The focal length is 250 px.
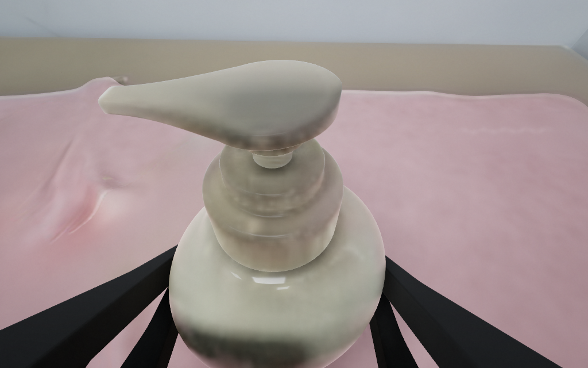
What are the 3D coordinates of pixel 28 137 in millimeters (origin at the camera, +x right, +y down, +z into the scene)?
(-300, -53, 288)

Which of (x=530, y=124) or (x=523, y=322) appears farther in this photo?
(x=530, y=124)

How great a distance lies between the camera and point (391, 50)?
0.445m

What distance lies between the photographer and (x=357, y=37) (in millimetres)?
460

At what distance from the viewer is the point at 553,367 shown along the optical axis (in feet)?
0.157

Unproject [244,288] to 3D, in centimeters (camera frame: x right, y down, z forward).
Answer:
(-1.2, 2.5, 6.1)

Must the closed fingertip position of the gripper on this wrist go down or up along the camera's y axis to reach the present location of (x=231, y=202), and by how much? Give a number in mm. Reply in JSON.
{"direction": "up", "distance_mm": 27}

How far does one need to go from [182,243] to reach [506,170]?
328 millimetres

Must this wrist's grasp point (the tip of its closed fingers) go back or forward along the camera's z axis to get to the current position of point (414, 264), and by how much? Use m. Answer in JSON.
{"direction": "forward", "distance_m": 0.096}

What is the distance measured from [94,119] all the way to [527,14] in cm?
69.1

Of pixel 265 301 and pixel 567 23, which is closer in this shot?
pixel 265 301

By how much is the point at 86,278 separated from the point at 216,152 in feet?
0.514

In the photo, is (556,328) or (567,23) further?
(567,23)

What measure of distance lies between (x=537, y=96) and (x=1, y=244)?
0.624 m

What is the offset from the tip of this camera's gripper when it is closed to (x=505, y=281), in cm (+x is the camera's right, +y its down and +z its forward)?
(17.4, 4.7, 8.7)

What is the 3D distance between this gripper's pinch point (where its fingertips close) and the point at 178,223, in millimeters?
150

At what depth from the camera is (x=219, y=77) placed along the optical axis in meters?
0.045

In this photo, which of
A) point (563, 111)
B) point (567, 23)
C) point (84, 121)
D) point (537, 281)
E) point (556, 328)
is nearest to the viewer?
point (556, 328)

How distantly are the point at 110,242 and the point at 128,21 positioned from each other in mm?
402

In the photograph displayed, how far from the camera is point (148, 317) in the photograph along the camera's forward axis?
18.3 cm

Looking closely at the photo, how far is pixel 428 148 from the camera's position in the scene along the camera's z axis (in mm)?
295

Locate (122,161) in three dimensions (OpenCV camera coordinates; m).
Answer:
(-0.183, -0.023, 0.270)

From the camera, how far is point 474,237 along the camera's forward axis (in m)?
0.226

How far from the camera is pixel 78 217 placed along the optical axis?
0.752 feet

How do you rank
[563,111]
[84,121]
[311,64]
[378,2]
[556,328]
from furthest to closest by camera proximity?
1. [378,2]
2. [563,111]
3. [84,121]
4. [556,328]
5. [311,64]

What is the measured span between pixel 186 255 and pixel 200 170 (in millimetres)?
208

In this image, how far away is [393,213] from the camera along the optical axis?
24.1 cm
